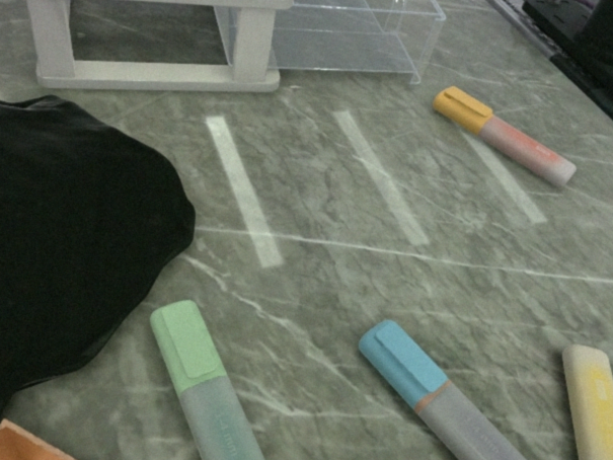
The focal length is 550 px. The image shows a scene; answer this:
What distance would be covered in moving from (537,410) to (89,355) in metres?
0.221

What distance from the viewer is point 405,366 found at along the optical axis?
0.260 m

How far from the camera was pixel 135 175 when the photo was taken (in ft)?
0.964

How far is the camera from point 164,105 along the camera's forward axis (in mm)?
382

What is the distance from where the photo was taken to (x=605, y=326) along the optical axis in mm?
325

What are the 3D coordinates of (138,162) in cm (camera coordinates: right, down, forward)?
(-9.2, -3.7, 29.8)

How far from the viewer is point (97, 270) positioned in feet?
0.883

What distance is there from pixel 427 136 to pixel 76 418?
30.7cm

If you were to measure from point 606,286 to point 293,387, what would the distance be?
0.219 meters

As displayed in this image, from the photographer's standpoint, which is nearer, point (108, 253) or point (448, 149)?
point (108, 253)

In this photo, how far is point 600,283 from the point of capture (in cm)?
34.9

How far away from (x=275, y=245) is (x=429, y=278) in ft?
0.307

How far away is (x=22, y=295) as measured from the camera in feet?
0.822

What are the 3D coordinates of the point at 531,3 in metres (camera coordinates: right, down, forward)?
(0.238, -0.239, 0.578)

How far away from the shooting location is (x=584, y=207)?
1.304ft

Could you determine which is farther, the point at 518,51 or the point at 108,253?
the point at 518,51

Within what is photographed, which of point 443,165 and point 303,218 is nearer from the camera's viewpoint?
point 303,218
